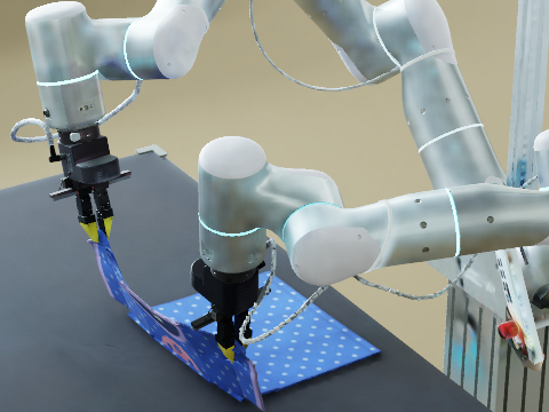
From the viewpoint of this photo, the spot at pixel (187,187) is 16 feet away.
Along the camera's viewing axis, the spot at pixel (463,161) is 16 feet out.
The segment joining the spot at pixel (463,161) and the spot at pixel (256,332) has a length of 2 feet.
